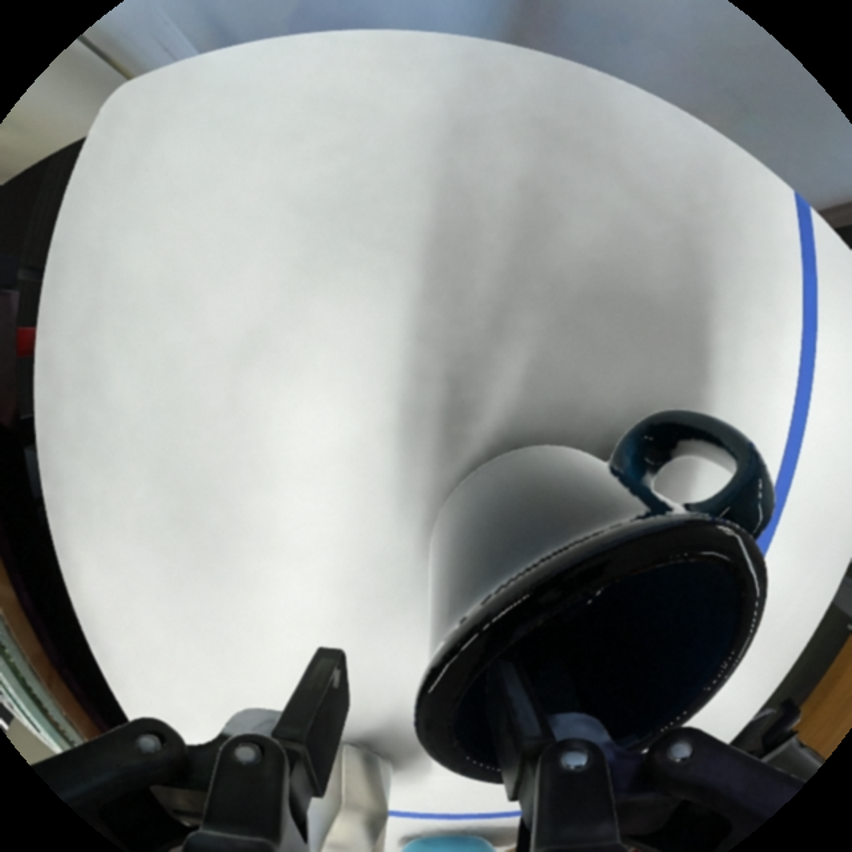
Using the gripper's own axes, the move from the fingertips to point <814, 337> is 262 mm right, 131 mm up and 46 mm forward.
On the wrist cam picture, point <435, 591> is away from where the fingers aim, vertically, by 21 mm up.
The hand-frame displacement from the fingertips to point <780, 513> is 244 mm right, 13 mm up and 71 mm forward.
